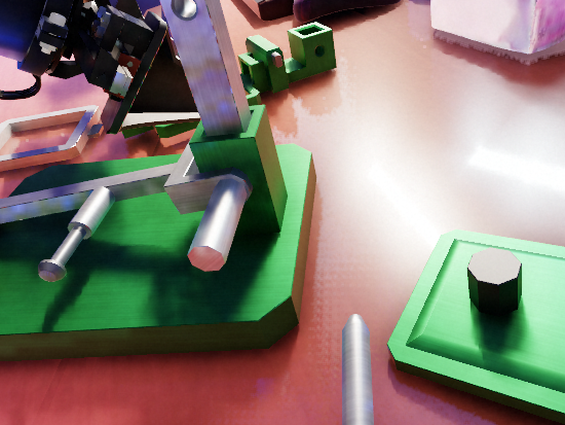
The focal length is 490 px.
Which one's nearer, the surface at (468, 307) or the surface at (422, 100)?
surface at (468, 307)

Judging from the image, how far is the surface at (120, 259) from the surface at (287, 2) (cm)?
33.4

which one is more distant the surface at (287, 2) or the surface at (120, 259)
surface at (287, 2)

